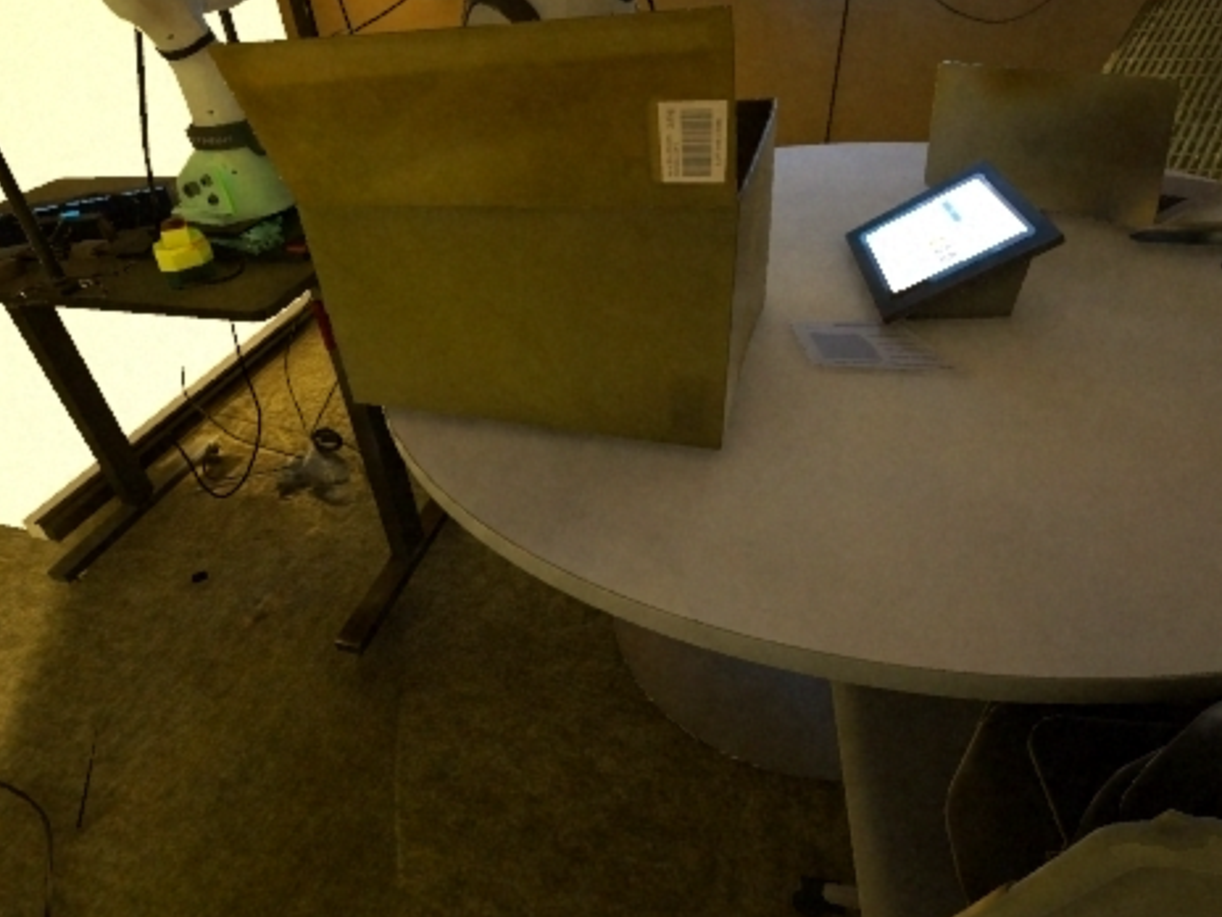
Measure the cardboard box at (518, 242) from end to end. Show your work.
Physical size ~ 51.4 cm
Endpoints: (312, 258), (771, 223)
Apparent size = sqrt((771 - 312)**2 + (258 - 223)**2) = 460 px
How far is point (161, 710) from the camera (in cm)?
149.2
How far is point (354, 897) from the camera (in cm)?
116.3
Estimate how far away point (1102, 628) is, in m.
0.55
